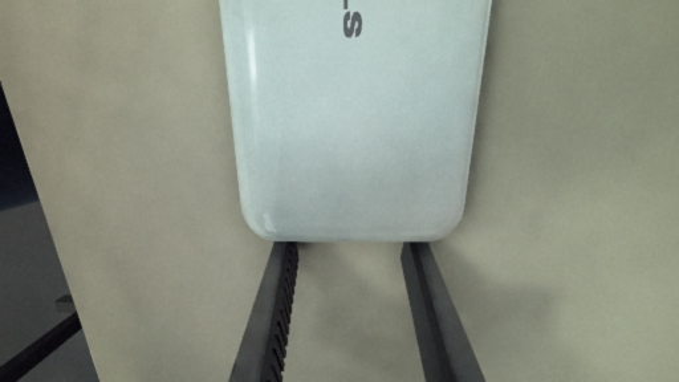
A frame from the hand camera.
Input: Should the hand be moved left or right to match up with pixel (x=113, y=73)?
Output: Left
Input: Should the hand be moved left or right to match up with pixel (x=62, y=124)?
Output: Left
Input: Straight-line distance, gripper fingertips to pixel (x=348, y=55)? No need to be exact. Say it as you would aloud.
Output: Three inches
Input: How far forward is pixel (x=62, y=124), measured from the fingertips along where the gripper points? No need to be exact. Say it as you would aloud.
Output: One inch
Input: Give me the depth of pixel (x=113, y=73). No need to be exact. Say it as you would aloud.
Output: Five inches
